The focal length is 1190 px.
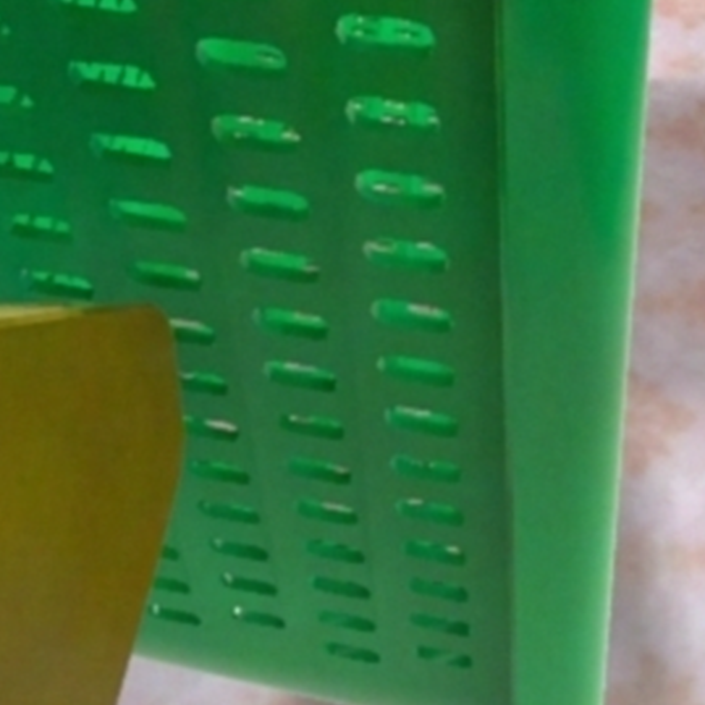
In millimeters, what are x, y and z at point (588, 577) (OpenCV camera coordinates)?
(21, 20, 106)

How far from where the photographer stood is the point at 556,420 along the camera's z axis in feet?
0.296

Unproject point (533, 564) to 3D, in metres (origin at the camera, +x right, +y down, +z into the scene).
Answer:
(0.016, 0.018, 0.103)

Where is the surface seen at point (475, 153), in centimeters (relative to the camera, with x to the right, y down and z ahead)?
(1.0, -1.6, 9.4)

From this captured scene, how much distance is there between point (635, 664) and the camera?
45.6cm

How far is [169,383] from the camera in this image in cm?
9.2

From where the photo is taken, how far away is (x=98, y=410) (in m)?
0.078

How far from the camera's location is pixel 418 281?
0.106m

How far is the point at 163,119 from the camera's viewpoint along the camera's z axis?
102 mm

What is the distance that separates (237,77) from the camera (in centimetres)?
9.6

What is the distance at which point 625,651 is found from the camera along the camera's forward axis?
46.0cm

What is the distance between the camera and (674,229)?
61.3 centimetres
